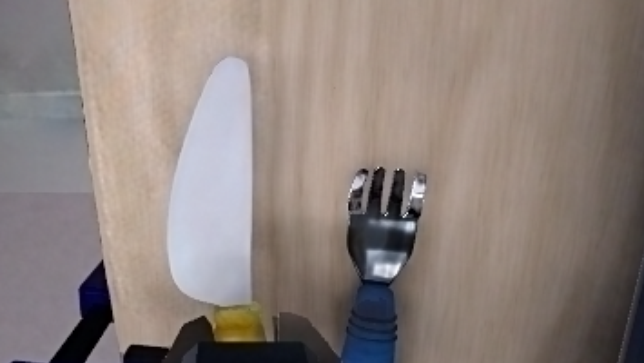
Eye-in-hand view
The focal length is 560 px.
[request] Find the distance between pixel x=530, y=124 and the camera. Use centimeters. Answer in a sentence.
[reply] In this image, the depth of pixel x=530, y=124 is roughly 21.0 cm.
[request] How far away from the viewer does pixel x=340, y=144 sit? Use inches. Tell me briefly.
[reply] Pixel x=340, y=144 appears at a camera distance of 8.2 in.
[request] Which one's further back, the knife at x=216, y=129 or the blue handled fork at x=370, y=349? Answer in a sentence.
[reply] Between the blue handled fork at x=370, y=349 and the knife at x=216, y=129, the one that lies farther from the camera is the blue handled fork.
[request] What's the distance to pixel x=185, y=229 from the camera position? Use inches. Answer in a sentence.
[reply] From the viewpoint of this photo, pixel x=185, y=229 is 6.5 in away.
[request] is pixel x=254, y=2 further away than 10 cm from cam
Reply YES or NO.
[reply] YES
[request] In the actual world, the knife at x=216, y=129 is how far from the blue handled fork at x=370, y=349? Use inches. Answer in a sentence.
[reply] The real-world distance between the knife at x=216, y=129 and the blue handled fork at x=370, y=349 is approximately 4.1 in.
